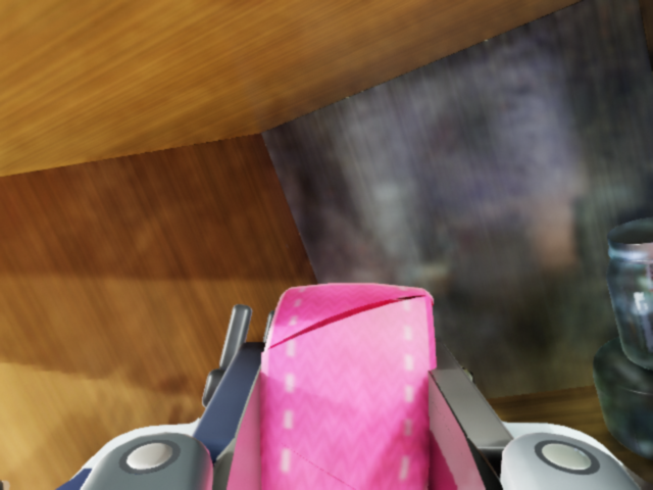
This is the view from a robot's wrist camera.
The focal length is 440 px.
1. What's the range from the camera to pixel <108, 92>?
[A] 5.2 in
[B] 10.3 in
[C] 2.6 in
A
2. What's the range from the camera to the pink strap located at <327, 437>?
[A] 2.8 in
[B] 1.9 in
A
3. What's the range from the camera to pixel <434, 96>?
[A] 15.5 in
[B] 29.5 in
A
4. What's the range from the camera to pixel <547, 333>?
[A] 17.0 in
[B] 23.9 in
A
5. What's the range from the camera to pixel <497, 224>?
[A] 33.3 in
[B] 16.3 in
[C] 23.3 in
B
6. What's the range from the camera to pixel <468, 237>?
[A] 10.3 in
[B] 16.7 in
B
